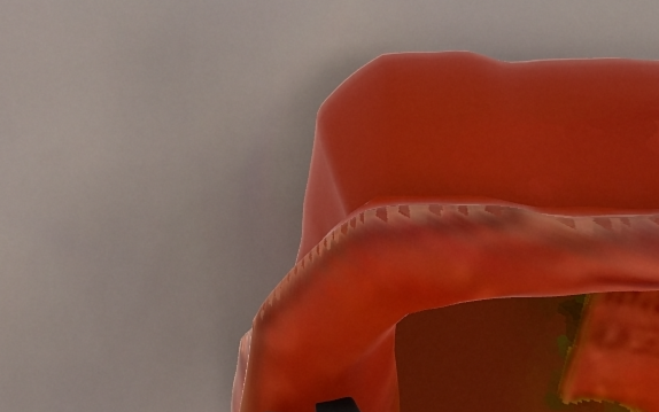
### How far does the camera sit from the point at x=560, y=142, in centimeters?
around 12.0 centimeters

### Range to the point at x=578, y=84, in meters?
around 0.134 meters

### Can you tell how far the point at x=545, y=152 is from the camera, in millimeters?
around 118 millimeters

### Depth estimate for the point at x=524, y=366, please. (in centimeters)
around 20.3 centimeters

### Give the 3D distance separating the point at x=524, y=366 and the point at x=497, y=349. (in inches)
around 0.5 inches

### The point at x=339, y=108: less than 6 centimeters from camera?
nope

